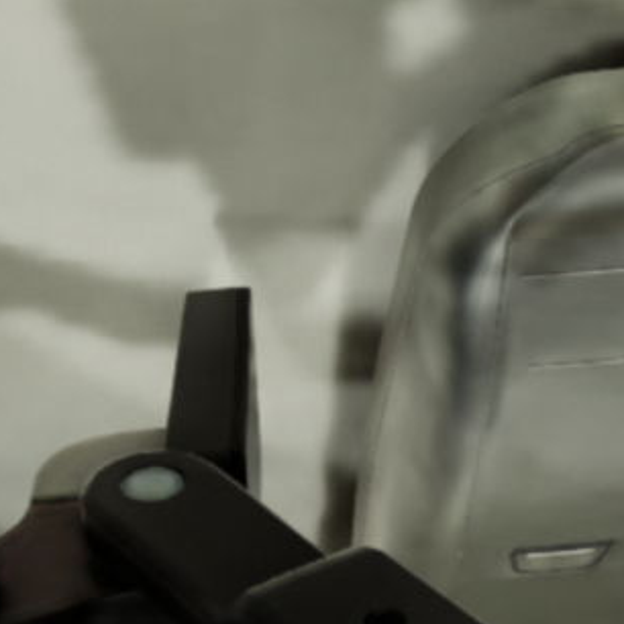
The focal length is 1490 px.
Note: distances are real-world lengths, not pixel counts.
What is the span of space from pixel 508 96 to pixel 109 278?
1.98 inches

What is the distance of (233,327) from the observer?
150mm

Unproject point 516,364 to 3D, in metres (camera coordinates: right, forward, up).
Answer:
(0.021, 0.151, -0.005)

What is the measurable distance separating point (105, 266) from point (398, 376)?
0.035 metres

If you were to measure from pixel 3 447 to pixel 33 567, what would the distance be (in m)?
0.078

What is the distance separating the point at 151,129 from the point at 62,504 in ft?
0.146

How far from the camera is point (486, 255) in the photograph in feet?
0.463

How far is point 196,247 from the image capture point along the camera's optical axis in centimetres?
16.8

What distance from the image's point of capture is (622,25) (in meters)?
0.148

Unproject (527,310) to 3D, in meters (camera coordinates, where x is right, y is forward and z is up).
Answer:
(0.021, 0.146, 0.000)

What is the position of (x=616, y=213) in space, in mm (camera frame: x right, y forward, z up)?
(28, 138, 9)

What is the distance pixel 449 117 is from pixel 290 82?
18 mm

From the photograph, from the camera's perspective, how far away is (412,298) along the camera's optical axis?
15.6 centimetres

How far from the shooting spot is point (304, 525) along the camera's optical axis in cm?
22.2

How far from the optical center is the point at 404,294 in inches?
6.28

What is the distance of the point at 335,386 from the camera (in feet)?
0.631

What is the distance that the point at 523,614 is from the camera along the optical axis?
206 millimetres
